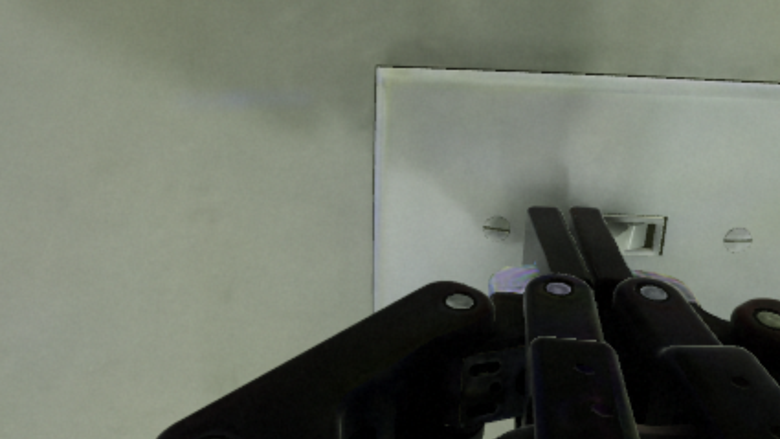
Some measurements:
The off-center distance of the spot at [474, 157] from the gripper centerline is 2 cm to the left.
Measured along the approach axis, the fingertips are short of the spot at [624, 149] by 1 cm.
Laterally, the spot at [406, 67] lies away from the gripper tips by 4 cm to the left.
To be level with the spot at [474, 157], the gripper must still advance 1 cm.
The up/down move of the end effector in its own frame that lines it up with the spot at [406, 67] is 4 cm up.
